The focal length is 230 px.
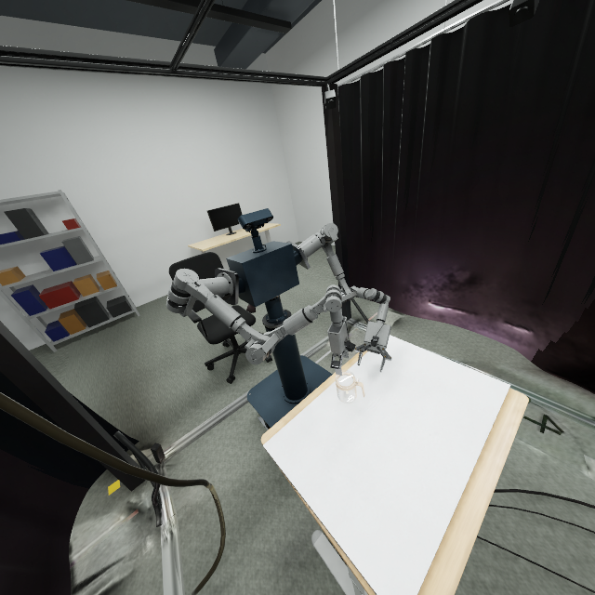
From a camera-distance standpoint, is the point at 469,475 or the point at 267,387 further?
the point at 267,387

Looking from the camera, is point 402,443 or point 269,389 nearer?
point 402,443

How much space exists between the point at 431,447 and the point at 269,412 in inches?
37.16

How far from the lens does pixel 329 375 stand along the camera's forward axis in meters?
1.583

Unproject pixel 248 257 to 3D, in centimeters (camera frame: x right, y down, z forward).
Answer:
(-21.5, -17.8, 100.5)

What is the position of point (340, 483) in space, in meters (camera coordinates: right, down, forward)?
(0.129, 0.556, 0.680)

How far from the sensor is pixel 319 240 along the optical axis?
3.891ft

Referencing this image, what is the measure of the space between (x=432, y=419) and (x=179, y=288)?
0.988m

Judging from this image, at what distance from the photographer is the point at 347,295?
128.0cm

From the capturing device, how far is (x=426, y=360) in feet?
3.373

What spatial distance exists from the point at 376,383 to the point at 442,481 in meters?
0.364

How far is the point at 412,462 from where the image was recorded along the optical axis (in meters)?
0.696

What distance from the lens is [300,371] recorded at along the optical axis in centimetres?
137.3

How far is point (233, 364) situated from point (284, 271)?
1.326 m

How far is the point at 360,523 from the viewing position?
0.597 m

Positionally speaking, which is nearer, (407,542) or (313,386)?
(407,542)

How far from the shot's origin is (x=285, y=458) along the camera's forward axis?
0.767 metres
